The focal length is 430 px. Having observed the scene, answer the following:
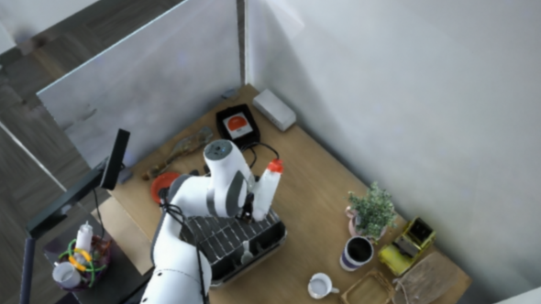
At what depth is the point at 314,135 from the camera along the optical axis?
1.784m

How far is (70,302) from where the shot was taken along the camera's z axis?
2116mm

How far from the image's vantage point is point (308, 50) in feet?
4.708

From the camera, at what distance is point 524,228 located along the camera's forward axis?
1.202m

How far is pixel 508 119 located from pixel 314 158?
79.4cm

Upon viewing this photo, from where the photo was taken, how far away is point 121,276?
1649 millimetres

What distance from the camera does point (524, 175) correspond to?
3.549 feet

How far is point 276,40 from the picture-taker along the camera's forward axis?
1542mm

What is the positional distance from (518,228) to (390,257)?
16.10 inches

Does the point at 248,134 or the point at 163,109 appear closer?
the point at 163,109

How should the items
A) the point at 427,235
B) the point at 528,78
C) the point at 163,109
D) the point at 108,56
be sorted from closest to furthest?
the point at 528,78 < the point at 108,56 < the point at 427,235 < the point at 163,109

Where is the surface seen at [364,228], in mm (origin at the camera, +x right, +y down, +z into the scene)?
(320, 261, 1447)

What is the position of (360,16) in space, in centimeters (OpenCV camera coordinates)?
(24.6, -36.9, 115.8)

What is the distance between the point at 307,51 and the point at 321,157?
450 mm

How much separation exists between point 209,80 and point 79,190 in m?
0.710

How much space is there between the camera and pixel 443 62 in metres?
1.049

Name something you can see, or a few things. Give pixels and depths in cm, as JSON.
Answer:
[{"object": "white tumbler", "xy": [363, 253], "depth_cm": 143.2}, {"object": "wooden crate", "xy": [367, 295], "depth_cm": 144.9}, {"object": "yellow toy vehicle", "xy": [402, 254], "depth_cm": 144.6}, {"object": "black box", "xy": [253, 135], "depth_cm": 172.4}, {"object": "green potted plant", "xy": [372, 218], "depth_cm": 147.4}]

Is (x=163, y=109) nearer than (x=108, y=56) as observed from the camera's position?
No
